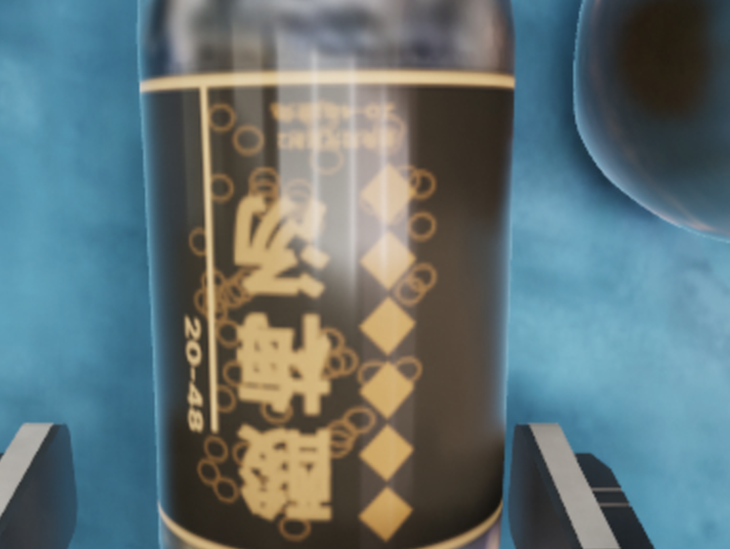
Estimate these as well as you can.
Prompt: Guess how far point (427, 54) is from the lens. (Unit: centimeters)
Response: roughly 12.1 cm

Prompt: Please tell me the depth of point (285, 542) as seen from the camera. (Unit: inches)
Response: roughly 5.1 in

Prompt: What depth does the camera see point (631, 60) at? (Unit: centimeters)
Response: roughly 13.7 cm

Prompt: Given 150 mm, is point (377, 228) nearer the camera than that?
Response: yes

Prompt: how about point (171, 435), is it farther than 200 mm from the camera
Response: no

